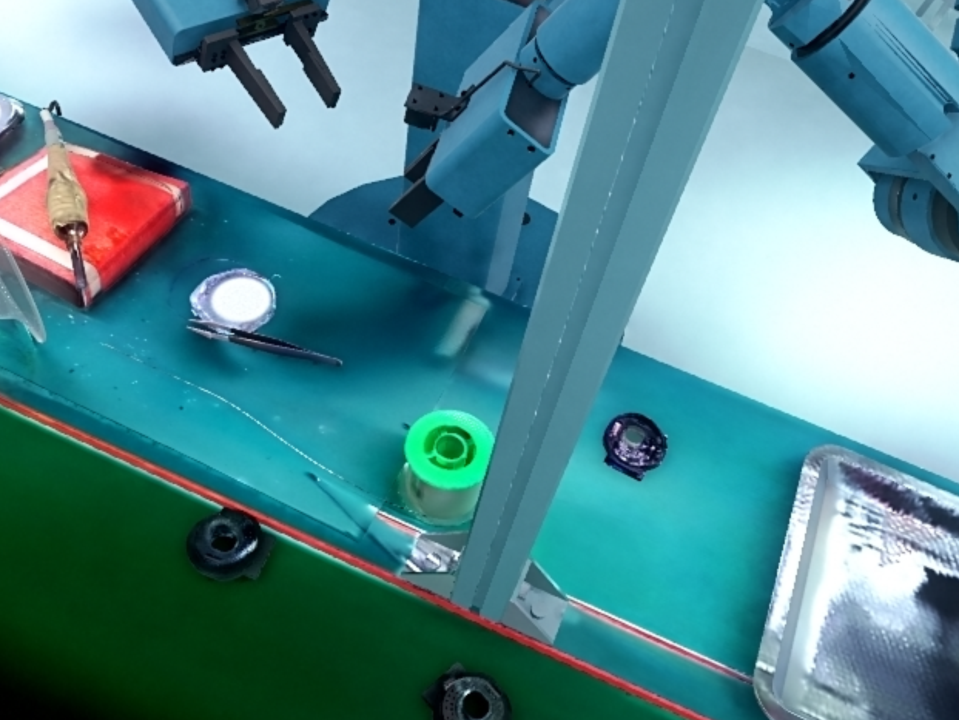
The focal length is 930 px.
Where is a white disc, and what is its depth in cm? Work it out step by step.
Pixel: (242, 310)
Endpoints: (197, 287), (275, 307)
Size in the image = √((275 - 197)² + (307 - 287)²) = 81 px
Physical size ≈ 6.8 cm
Distance = focal length × physical size / size in the image = 930 × 6.8 / 81 = 78.1 cm
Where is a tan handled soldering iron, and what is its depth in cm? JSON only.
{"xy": [70, 218], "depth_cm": 72.6}
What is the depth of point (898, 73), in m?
0.56
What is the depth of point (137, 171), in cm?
81.5
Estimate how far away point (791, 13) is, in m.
0.57
